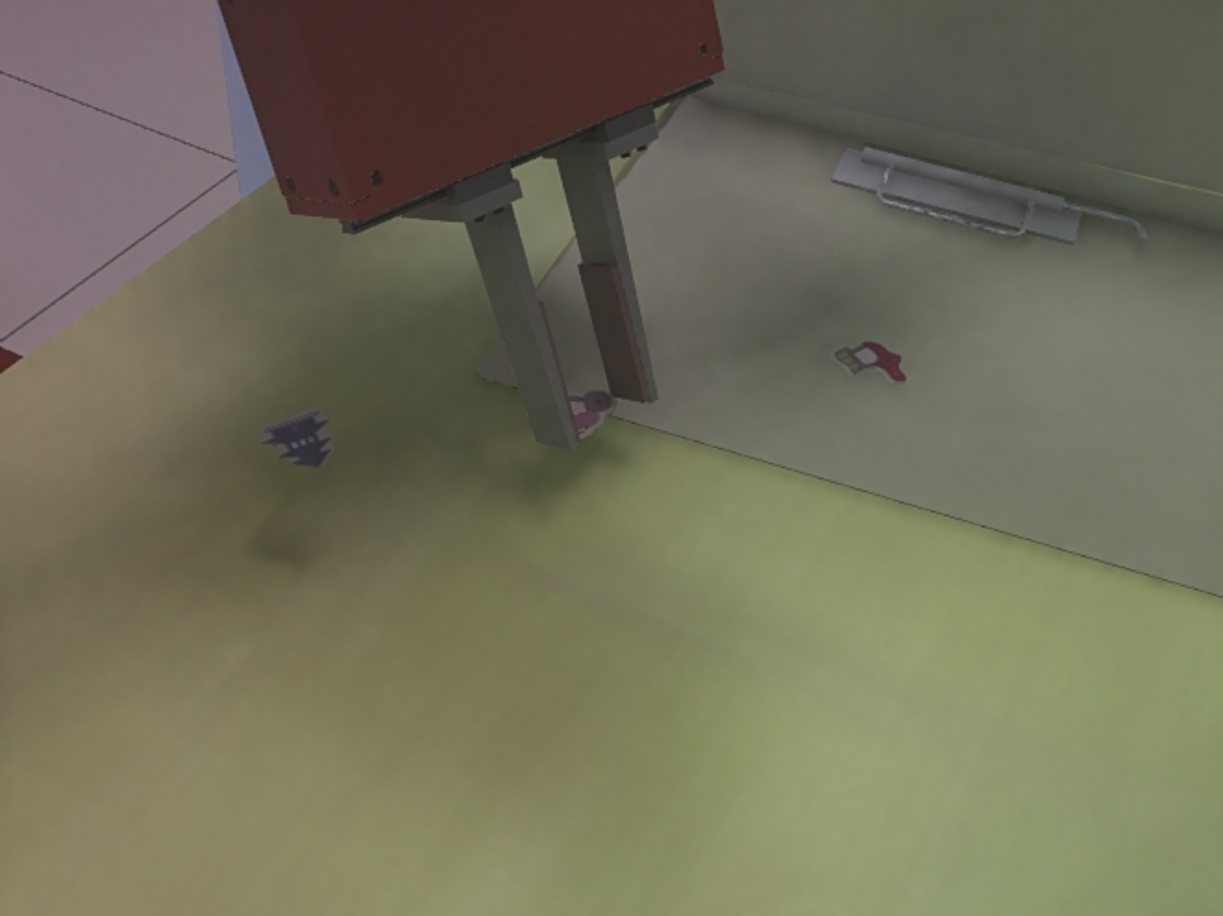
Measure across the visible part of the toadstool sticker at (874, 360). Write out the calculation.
Actual size ≈ 3.0 cm
Opposite edges: (829, 353), (899, 365)
Apparent size = √((899 − 829)² + (365 − 353)²) = 71 px
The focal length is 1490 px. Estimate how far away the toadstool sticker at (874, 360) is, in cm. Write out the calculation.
Distance from the camera = focal length × actual size / apparent size = 1490 × 3.0 / 71 = 63.0 cm
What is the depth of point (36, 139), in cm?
195.7
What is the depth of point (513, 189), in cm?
48.4
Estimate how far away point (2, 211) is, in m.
1.837
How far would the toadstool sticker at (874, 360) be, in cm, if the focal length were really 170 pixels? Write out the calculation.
Distance from the camera = focal length × actual size / apparent size = 170 × 3.0 / 71 = 7.2 cm
